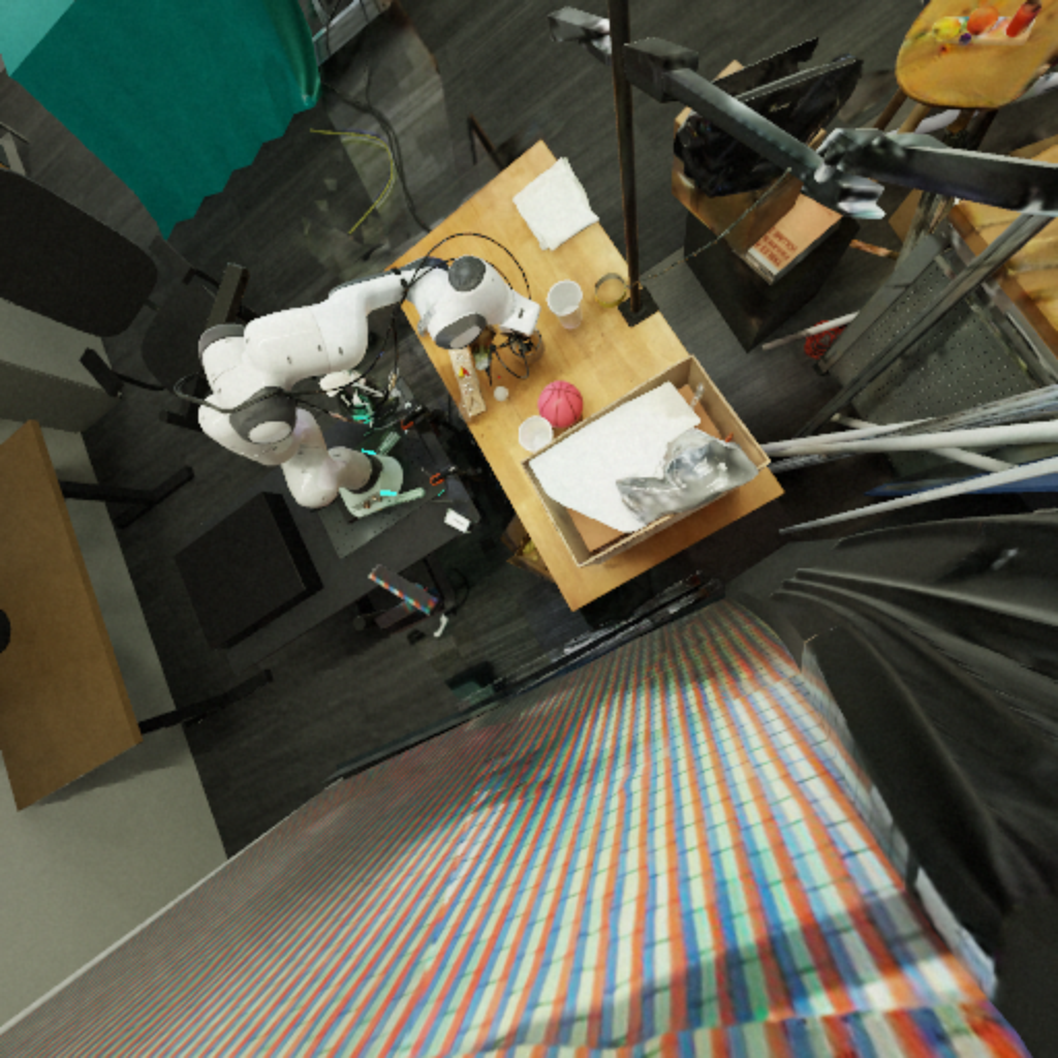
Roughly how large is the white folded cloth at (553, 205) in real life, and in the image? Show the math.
Real size ≈ 16.9 cm
Endpoints: (527, 221), (582, 188)
Size in the image = √((582 − 527)² + (221 − 188)²) = 64 px
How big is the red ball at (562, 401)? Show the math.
Real size ≈ 10.6 cm
Endpoints: (545, 419), (576, 388)
Size in the image = √((576 − 545)² + (419 − 388)²) = 44 px
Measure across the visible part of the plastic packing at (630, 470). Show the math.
Real size ≈ 34.1 cm
Endpoints: (564, 504), (717, 427)
Size in the image = √((717 − 564)² + (504 − 427)²) = 171 px
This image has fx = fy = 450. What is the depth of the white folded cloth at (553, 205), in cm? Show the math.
Depth = focal length × real size ÷ size in the image = 450 × 16.9 ÷ 64 = 118.8 cm
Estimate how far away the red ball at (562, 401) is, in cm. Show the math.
Depth = focal length × real size ÷ size in the image = 450 × 10.6 ÷ 44 = 108.4 cm
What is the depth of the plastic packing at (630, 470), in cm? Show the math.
Depth = focal length × real size ÷ size in the image = 450 × 34.1 ÷ 171 = 89.7 cm
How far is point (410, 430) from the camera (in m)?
1.462
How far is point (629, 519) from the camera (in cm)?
86.8
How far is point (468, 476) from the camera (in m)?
1.466
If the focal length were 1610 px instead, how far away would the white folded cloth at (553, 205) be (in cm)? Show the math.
Depth = focal length × real size ÷ size in the image = 1610 × 16.9 ÷ 64 = 425.1 cm
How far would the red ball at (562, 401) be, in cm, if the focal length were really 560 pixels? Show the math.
Depth = focal length × real size ÷ size in the image = 560 × 10.6 ÷ 44 = 134.9 cm
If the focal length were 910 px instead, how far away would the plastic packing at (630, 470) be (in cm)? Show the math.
Depth = focal length × real size ÷ size in the image = 910 × 34.1 ÷ 171 = 181.5 cm
